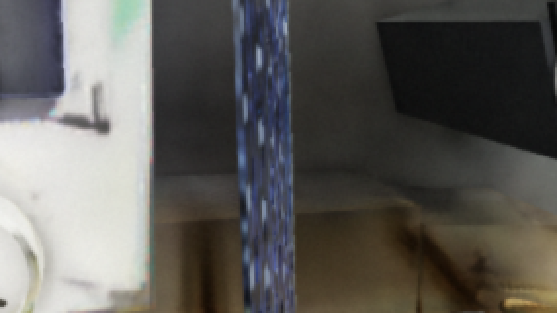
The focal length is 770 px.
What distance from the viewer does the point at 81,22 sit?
1.275 feet

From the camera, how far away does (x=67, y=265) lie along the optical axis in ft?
1.333

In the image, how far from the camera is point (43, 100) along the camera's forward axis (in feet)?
1.281

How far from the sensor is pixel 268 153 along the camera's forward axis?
0.218 m

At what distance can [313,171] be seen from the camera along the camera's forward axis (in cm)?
114.8

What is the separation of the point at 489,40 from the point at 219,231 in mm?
367

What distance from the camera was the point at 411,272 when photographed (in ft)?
3.136

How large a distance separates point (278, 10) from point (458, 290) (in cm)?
78.6

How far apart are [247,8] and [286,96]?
100 millimetres

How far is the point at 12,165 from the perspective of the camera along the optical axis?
392mm

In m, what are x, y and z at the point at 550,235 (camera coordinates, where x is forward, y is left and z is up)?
(0.987, -0.355, -0.103)

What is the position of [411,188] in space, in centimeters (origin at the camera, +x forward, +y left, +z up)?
(117.5, -20.5, -5.0)

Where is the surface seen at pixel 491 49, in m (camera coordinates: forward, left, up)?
(0.820, -0.228, 0.114)

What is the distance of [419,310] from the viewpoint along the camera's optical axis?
0.972 meters

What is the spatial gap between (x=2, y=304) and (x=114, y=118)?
11.0 cm

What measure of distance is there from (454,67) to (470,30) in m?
0.075

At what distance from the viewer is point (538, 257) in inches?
38.91
